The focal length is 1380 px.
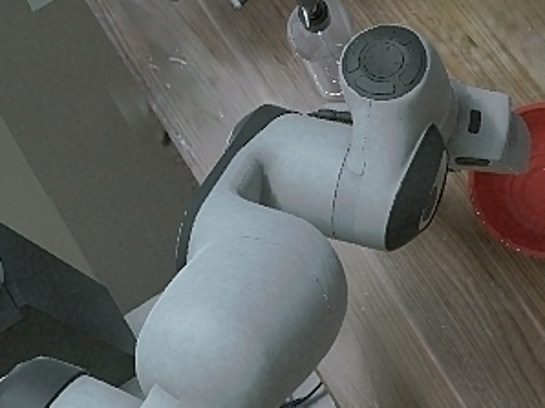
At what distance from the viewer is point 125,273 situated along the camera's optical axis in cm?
242.5

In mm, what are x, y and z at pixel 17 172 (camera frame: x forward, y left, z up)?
(2515, 463, 57)

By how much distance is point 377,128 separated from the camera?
3.591ft

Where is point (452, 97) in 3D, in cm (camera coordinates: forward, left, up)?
(119.7, -15.7, 9.2)

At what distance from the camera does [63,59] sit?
8.379ft

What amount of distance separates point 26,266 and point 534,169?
2.006 ft

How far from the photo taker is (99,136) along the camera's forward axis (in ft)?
8.20

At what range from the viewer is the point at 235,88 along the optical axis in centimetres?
154.3

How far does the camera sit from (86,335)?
5.685ft

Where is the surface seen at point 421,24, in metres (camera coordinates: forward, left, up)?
(1.518, -0.164, 0.197)

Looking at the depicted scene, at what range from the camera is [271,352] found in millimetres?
837

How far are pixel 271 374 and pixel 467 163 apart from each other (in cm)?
45.3

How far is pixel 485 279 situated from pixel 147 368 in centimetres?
66.2

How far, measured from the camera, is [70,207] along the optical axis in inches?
97.51

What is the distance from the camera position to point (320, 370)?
4.737 ft
